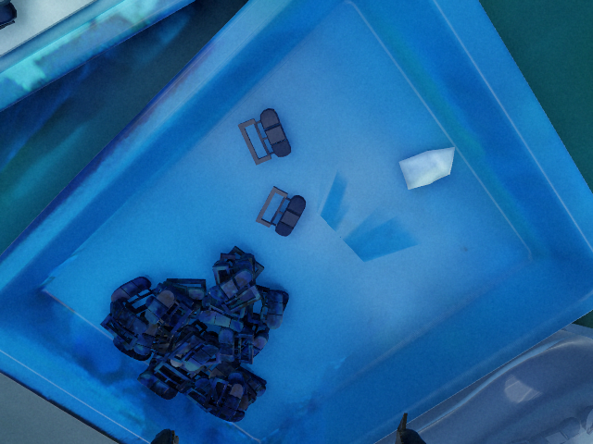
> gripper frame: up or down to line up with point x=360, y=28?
up
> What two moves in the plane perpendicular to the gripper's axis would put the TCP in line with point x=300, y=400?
right by 0.4 cm; down by 17.4 cm
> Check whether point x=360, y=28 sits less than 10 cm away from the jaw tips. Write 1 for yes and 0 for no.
0
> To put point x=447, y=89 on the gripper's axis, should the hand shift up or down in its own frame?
up
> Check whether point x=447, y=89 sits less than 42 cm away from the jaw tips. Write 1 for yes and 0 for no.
1
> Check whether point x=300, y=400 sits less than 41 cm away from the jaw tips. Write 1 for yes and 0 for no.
1
